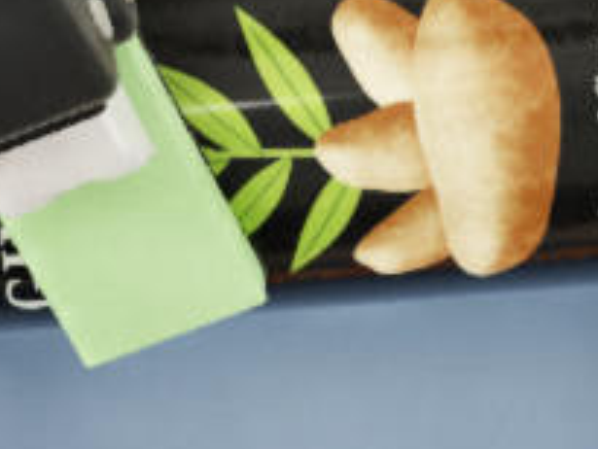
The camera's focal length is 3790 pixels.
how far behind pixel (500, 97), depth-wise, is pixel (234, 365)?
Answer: Around 200 millimetres.
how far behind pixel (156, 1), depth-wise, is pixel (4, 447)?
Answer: Around 191 millimetres.
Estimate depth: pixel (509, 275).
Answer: Around 426 millimetres.
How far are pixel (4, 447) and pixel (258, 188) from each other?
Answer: Around 198 millimetres.
